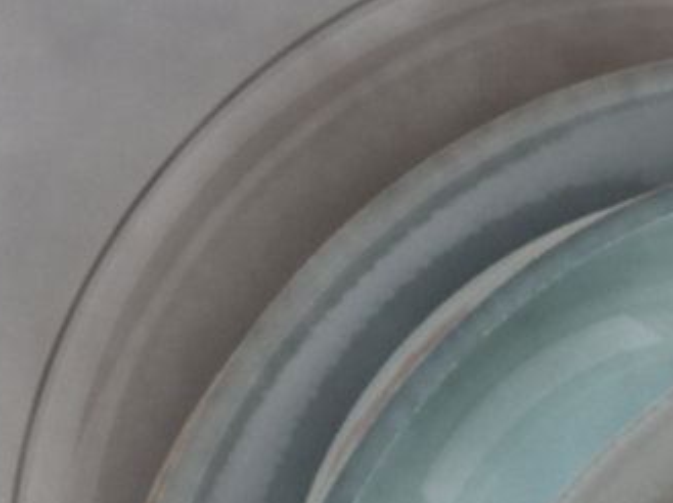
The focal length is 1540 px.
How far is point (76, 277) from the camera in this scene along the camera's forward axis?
198mm

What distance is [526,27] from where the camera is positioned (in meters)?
0.210

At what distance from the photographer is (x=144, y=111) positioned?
194mm

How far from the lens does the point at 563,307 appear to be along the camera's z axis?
186 millimetres

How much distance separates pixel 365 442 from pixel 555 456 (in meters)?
0.064

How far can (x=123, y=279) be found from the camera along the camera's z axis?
201 millimetres

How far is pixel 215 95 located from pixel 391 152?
1.08 inches

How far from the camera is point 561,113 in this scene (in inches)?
6.64

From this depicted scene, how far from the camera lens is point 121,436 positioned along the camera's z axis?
209 millimetres

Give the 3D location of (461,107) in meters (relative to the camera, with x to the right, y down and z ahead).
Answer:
(0.017, -0.020, 0.212)

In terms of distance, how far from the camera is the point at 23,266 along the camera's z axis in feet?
0.637

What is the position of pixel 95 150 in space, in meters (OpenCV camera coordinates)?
(-0.030, -0.013, 0.193)

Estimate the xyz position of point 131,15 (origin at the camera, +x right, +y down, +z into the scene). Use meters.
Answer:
(-0.025, -0.029, 0.188)

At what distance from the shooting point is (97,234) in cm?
19.7
